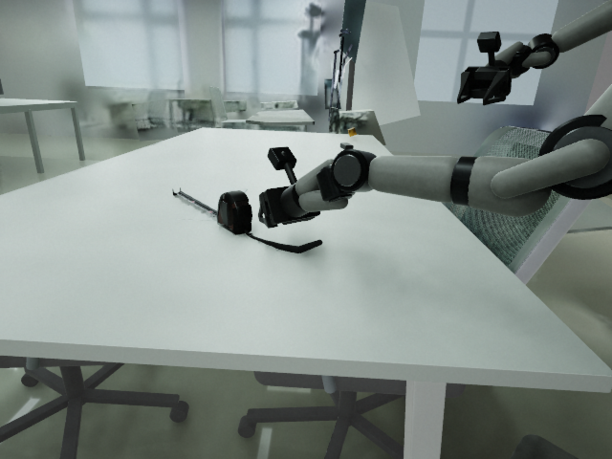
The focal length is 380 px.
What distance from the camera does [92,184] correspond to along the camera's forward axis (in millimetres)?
1127

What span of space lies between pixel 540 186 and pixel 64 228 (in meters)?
0.85

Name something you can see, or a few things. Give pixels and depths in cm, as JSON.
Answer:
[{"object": "black rounded gadget", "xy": [232, 207], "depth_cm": 77.4}]

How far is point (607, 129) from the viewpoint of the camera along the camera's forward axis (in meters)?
0.38

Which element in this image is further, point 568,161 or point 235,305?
point 235,305

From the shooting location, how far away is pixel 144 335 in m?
0.47

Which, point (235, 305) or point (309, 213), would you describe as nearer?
point (235, 305)

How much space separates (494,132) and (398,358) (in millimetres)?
794

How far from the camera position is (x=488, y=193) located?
44.7 centimetres

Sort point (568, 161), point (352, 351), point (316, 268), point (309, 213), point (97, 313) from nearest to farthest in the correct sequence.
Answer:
point (568, 161) < point (352, 351) < point (97, 313) < point (316, 268) < point (309, 213)

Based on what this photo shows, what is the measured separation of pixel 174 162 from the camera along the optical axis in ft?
4.86

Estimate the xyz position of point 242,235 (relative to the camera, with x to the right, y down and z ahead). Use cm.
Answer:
(-13.4, 1.3, 79.2)

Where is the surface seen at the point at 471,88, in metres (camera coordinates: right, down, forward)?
(0.409, -0.347, 0.927)

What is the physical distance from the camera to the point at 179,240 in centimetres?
75.5

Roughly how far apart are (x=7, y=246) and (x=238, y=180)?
2.189 ft

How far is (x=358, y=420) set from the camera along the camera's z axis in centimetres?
109.6

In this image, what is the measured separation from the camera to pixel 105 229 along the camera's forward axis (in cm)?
79.7

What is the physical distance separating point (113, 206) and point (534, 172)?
904 millimetres
